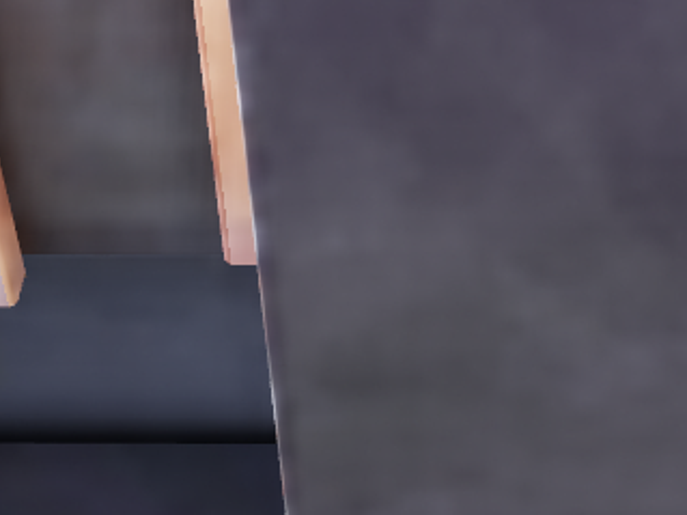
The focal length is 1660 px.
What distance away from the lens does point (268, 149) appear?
0.10 metres

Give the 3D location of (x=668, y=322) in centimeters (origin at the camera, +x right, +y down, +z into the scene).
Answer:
(2.2, 0.4, 11.4)

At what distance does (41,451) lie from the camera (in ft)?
0.66

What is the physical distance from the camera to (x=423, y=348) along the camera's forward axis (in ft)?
0.38

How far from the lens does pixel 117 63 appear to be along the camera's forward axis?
0.14 m

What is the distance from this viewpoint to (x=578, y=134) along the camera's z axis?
0.337 ft

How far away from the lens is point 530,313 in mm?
114

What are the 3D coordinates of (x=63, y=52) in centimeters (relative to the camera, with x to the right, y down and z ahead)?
(-2.4, -1.8, 14.3)

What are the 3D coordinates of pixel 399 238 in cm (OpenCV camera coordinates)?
(0.4, -0.1, 11.0)

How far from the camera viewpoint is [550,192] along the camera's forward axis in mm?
106

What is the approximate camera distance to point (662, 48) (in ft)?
0.32

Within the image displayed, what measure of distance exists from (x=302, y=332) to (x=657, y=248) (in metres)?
0.03

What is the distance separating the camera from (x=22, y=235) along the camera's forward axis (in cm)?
15.9

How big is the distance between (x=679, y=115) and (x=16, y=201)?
0.07m
